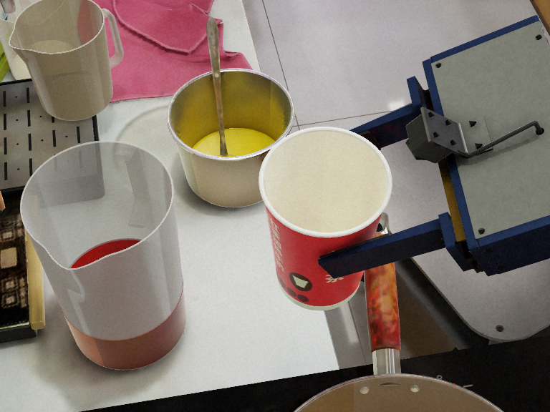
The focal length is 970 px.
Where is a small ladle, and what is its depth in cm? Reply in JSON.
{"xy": [215, 51], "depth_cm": 108.9}
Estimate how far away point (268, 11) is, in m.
2.602
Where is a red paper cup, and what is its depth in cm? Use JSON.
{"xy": [329, 166], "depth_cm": 70.6}
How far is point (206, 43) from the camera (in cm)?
127.1
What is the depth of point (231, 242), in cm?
107.1
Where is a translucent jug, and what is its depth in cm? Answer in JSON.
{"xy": [60, 41], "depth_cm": 115.2}
